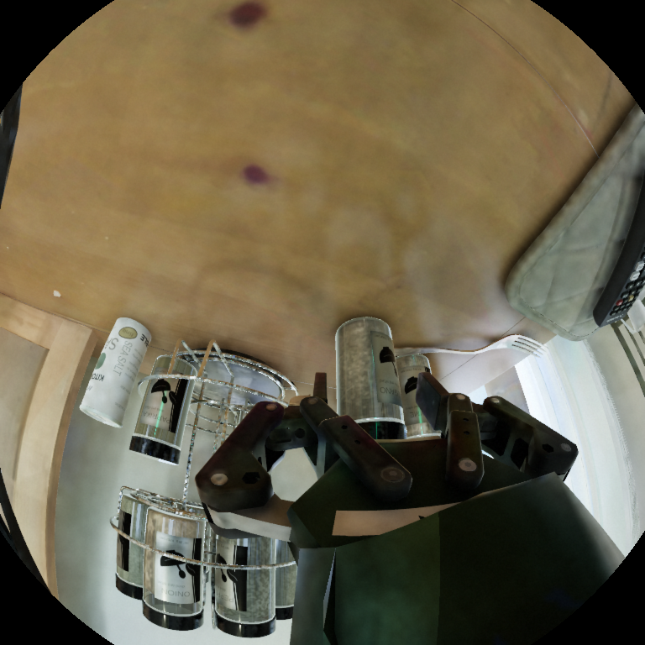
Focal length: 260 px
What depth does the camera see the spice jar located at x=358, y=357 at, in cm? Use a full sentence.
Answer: Seen from the camera, the spice jar located at x=358, y=357 lies at a depth of 16.6 centimeters.
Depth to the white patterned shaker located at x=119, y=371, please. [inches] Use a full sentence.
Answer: The camera sees the white patterned shaker located at x=119, y=371 at a depth of 6.5 inches.
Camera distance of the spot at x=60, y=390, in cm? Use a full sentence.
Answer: The distance from the camera to the spot at x=60, y=390 is 16.0 centimeters.
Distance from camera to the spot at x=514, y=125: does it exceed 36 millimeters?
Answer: Yes.
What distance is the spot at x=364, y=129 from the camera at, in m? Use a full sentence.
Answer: The spot at x=364, y=129 lies at roughly 0.090 meters from the camera.
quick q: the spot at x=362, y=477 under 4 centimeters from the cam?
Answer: No.
